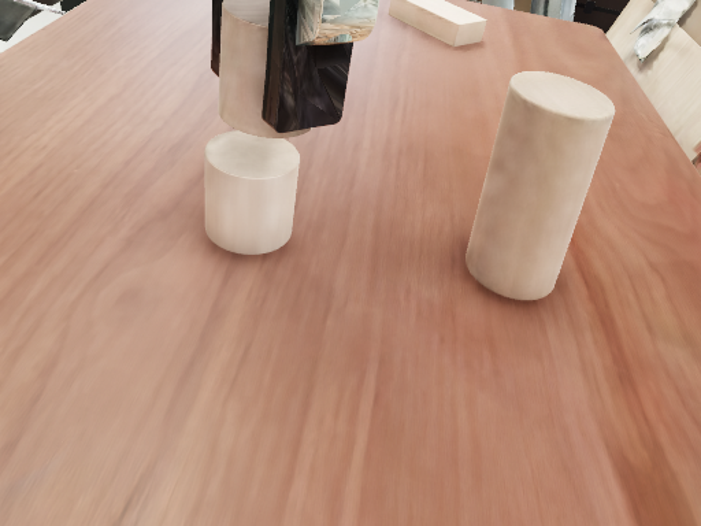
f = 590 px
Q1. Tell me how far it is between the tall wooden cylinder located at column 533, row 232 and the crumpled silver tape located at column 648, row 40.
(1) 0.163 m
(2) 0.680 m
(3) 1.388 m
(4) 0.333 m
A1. (4) 0.333 m

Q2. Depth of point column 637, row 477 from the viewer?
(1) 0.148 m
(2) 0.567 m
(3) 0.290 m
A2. (1) 0.148 m

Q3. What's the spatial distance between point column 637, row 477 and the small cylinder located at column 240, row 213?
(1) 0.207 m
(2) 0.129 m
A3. (2) 0.129 m

